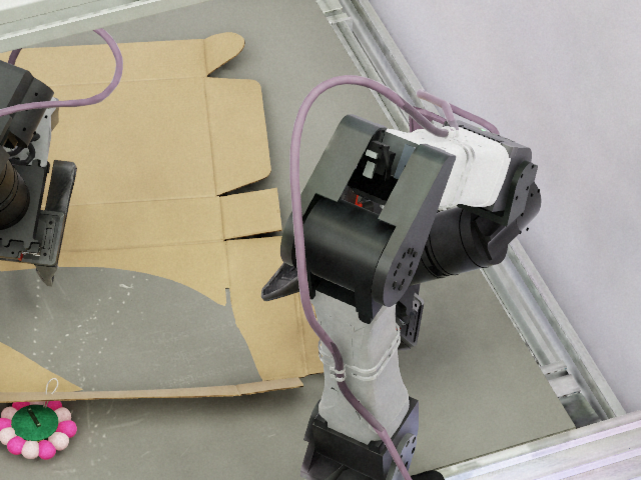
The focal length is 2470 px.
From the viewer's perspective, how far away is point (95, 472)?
221.6 centimetres

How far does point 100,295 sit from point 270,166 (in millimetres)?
243

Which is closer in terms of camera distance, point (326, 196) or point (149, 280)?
point (326, 196)

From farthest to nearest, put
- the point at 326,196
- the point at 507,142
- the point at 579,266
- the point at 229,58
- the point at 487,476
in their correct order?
the point at 229,58 > the point at 579,266 > the point at 487,476 > the point at 507,142 > the point at 326,196

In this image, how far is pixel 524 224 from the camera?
2.179 m

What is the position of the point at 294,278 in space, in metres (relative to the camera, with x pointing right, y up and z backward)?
(-0.022, -0.034, -2.155)

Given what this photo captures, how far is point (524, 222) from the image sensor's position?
7.140ft

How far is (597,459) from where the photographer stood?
223.8 centimetres

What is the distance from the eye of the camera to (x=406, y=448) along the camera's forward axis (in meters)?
2.075

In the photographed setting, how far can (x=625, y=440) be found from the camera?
2254 mm

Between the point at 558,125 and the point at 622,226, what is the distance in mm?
136

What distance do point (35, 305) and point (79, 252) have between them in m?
0.080

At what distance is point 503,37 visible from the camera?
240.9cm

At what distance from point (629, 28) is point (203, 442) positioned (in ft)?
1.755

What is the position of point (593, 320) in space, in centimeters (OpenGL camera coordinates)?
(26.2, -7.7, -237.4)

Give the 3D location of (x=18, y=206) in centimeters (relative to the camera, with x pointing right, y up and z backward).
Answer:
(-26.9, 3.0, -220.4)

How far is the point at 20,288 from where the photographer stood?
7.778 ft

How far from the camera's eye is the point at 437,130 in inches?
76.67

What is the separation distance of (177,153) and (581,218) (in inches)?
16.86

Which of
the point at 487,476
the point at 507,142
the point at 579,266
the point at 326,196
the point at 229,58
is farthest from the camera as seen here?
the point at 229,58

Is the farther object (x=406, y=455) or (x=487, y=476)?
(x=487, y=476)

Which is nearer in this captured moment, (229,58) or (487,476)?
(487,476)

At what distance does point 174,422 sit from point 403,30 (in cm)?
61.7
